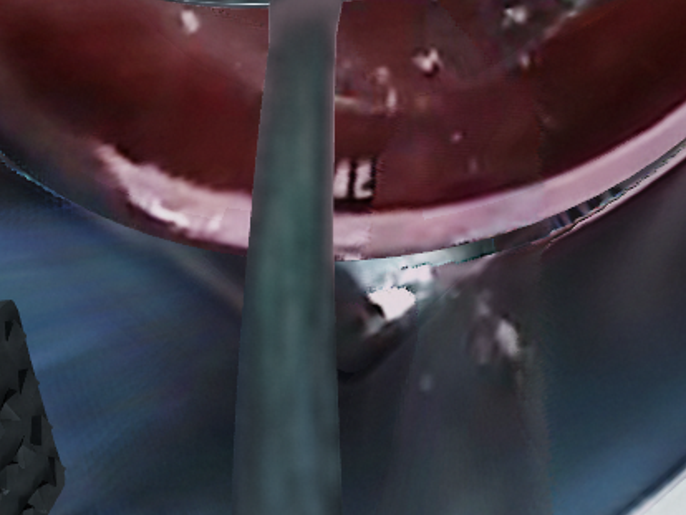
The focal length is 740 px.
(1) Taking the spot at (20, 343) as the closer one, how much farther is the spot at (469, 187)?
Solution: The spot at (469, 187) is 23.1cm farther back.
(2) camera to the spot at (585, 469) distance pls
Solution: That's 15.3cm.
(3) How far is the spot at (249, 277) from where the picture was taken?
Solution: It's 21.4cm away.
(4) Give me the depth of the spot at (191, 366).
Solution: The spot at (191, 366) sits about 29.4cm away.
(5) Distance of the spot at (637, 226) from the lens?
Solution: That's 26.0cm.
